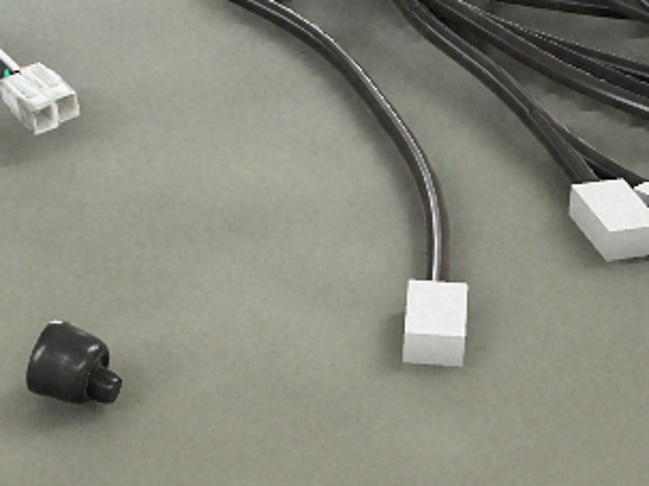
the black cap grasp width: 2.3 centimeters.
